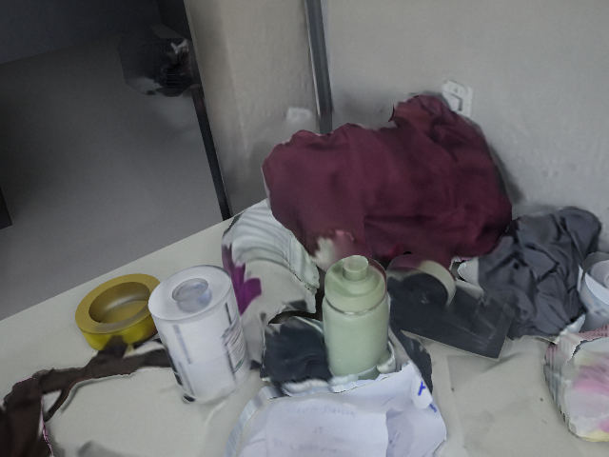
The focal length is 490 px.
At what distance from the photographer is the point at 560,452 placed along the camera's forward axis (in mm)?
557

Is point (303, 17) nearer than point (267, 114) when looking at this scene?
Yes

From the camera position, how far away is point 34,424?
1.991 ft

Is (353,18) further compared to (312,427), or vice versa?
(353,18)

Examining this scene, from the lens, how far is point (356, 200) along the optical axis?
724mm

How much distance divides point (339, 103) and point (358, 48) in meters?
0.162

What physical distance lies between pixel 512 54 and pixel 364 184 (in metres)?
0.282

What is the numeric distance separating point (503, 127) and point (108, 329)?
0.669 meters

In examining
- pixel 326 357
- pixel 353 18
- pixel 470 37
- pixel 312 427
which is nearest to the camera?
pixel 312 427

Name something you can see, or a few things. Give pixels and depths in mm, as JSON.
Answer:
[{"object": "charcoal garment", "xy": [545, 274], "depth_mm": 679}, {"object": "white cylinder", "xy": [215, 350], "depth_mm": 579}, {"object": "tape dispenser", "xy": [416, 305], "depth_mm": 657}, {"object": "maroon garment", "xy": [455, 174], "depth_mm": 777}, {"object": "dark brown strap", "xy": [154, 350], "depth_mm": 701}, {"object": "pale green bottle", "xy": [355, 357], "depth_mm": 566}]

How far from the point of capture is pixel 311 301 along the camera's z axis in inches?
25.82

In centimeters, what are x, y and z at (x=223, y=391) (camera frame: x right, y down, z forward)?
(-10.5, 21.1, 63.0)

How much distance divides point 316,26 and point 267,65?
0.428 feet

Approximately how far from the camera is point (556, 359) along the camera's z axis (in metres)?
0.623

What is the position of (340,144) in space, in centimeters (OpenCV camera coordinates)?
(6.3, -14.9, 86.5)

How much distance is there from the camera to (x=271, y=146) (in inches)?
45.98

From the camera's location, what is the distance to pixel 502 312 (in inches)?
25.40

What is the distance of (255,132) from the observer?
3.680ft
